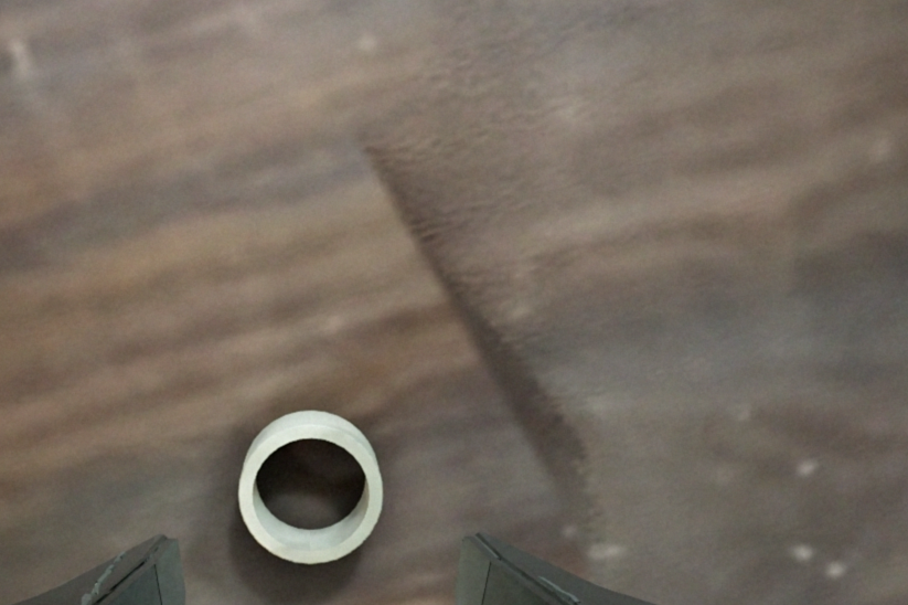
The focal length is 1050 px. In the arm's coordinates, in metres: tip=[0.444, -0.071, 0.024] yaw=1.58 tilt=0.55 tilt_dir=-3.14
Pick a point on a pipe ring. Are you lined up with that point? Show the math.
Pipe ring: pixel (327, 542)
Spot straight below the gripper: (316, 451)
Offset right in the picture ≈ 0.002 m
Offset up in the picture ≈ -0.013 m
Picture right, in the arm's axes = (cos(yaw), sin(yaw)) = (cos(1.58), sin(1.58)) = (-0.009, 1.000)
Picture up, in the arm's axes = (-sin(yaw), cos(yaw)) = (-1.000, -0.009)
Move = offset right × picture right + offset up × picture up = 0.002 × (-0.009, 1.000) + (-0.013) × (-1.000, -0.009) = (0.013, 0.002) m
Target = tip + move = (0.444, -0.071) + (0.013, 0.002) = (0.457, -0.069) m
Distance to move = √(0.013² + 0.002²) = 0.013 m
Lined up (within 0.02 m)? 0.013 < 0.02, so yes
